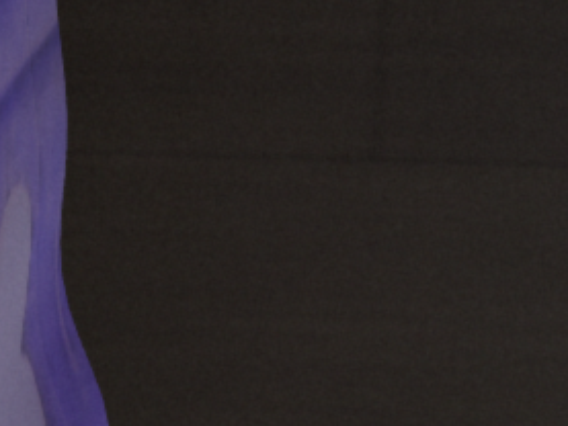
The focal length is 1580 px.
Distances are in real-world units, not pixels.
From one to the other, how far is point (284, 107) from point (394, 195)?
0.232 feet

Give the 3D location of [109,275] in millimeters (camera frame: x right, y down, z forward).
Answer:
(-87, 31, 786)

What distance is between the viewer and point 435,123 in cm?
77.5

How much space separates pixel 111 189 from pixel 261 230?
7.7 cm

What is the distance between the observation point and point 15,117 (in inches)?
14.56

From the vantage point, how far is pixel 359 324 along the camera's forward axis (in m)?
0.80

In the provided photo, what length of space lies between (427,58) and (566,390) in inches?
7.41

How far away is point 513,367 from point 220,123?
7.73 inches

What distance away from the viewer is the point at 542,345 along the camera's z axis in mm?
809

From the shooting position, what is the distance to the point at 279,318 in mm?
797

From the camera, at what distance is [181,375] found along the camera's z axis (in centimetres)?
80.2

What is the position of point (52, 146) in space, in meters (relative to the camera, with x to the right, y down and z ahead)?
(-0.063, -0.018, 0.430)

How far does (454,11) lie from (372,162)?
82 millimetres

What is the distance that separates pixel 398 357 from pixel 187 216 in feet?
0.43

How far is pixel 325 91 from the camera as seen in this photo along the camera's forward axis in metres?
0.77

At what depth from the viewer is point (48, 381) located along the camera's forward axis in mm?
429

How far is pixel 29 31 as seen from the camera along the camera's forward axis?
0.40 metres

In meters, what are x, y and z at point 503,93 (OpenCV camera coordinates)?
(0.105, -0.058, 0.773)
